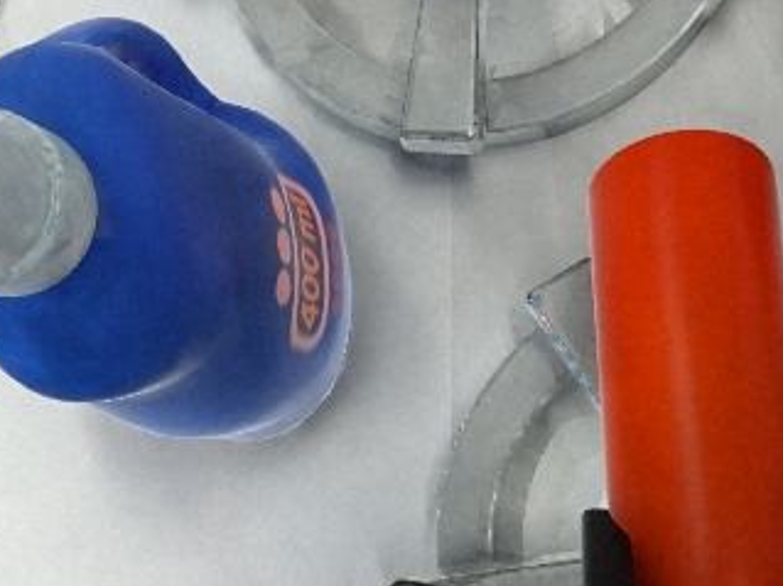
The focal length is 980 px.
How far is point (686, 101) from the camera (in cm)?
23.4
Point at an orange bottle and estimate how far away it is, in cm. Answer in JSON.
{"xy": [713, 239], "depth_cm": 16.3}
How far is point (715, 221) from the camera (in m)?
0.164
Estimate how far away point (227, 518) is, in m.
0.244
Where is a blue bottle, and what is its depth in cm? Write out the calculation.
Location: (266, 322)
Edges: (140, 429), (162, 37)
Apparent span = sqrt((162 - 140)^2 + (429 - 37)^2) = 393 px
Physical span ≈ 7.3 cm
Depth = focal length * physical span / apparent span = 980 * 7.3 / 393 = 18.2 cm
